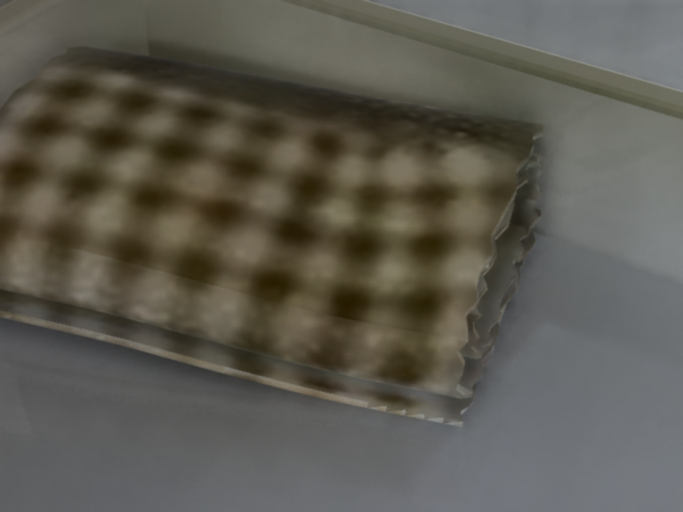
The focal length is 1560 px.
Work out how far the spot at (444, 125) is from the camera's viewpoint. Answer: ~0.364 m.
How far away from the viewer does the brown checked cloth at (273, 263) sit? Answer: ~0.330 m.
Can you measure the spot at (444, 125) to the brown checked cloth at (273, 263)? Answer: ~0.060 m.
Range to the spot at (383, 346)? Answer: ~0.323 m.
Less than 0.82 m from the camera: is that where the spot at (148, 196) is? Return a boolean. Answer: True
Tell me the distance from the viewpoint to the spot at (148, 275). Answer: ~0.333 m.
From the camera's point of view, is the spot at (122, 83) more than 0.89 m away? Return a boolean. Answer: False
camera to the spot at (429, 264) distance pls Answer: ~0.327 m.
